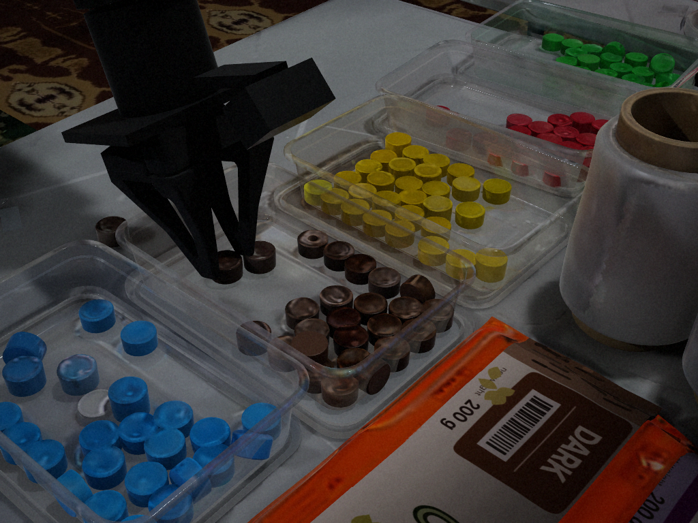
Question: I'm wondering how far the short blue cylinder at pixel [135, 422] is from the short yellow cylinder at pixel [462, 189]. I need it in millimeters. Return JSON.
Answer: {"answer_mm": 268}

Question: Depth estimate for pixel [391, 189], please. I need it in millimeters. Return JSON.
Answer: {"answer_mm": 579}

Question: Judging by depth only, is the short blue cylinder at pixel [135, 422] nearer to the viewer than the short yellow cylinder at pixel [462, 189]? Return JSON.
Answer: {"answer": true}

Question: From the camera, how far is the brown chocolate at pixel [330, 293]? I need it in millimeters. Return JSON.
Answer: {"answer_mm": 484}

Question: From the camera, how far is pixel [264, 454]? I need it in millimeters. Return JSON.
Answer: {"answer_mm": 391}

